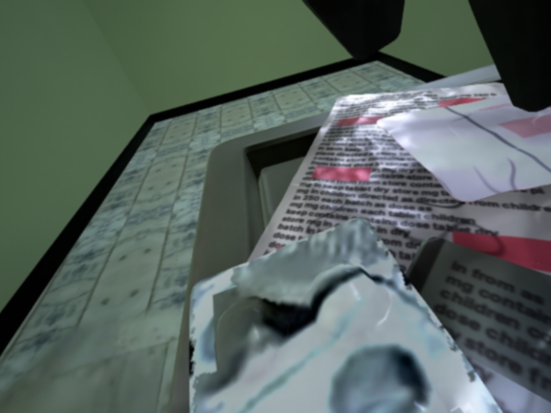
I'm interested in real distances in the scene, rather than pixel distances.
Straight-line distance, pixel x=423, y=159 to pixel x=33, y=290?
69.8 inches
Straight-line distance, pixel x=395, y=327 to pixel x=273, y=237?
1.5 inches
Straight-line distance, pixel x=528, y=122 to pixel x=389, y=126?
1.5 inches
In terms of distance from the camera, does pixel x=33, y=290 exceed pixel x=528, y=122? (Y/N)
Y
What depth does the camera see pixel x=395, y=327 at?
1.5 inches
